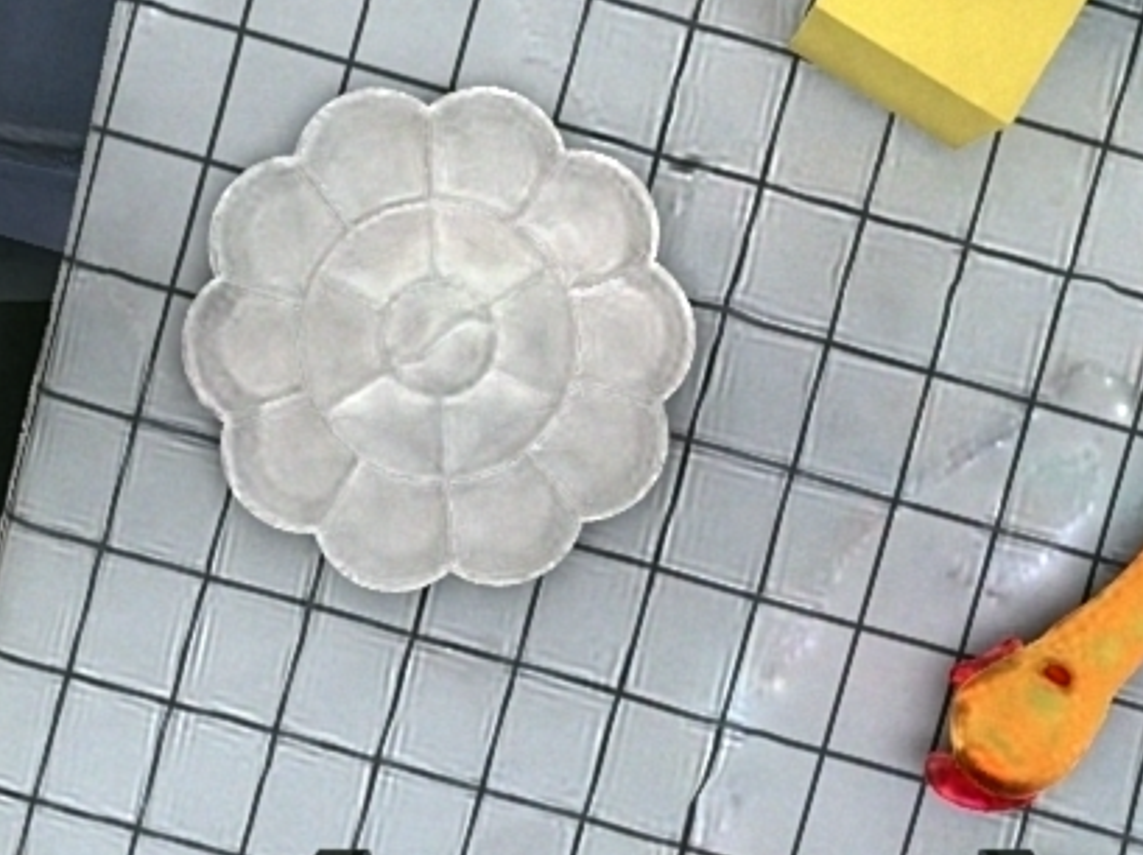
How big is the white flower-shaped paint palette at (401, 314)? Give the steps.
Real size: about 17.9 cm
Endpoints: (224, 193), (651, 485)
Apparent size = sqrt((651 - 224)^2 + (485 - 193)^2) = 517 px
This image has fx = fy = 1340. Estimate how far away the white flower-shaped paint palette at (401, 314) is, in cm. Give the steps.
Depth = focal length * real size / apparent size = 1340 * 17.9 / 517 = 46.4 cm
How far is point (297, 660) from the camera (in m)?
0.480
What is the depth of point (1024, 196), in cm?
48.1
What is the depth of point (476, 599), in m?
0.481
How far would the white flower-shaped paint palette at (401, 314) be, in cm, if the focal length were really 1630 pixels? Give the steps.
Depth = focal length * real size / apparent size = 1630 * 17.9 / 517 = 56.4 cm
